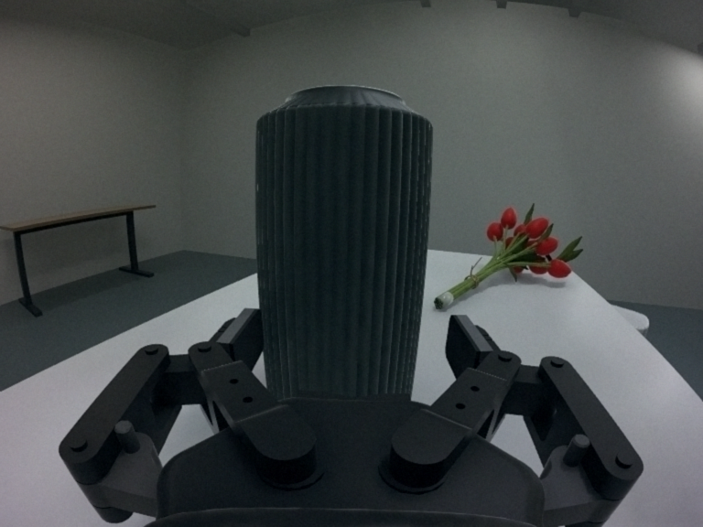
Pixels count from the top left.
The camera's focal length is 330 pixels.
In this image, the depth of pixel 455,282 is roughly 52.4 centimetres.
The red flowers seen at 514,254 has a depth from the camera of 52.0 centimetres.
Seen from the camera, pixel 426,134 lies at a depth of 14.8 centimetres.
For pixel 594,430 versus pixel 291,282, the deeper object is pixel 291,282.
In this photo, of pixel 220,471 and pixel 369,262, the more distant one is pixel 369,262.
The distance from pixel 455,282 to the red flowers seen at 514,254 is 11.9 centimetres.
Taking depth into account, pixel 220,471 and pixel 176,361 are 5.7 centimetres apart.
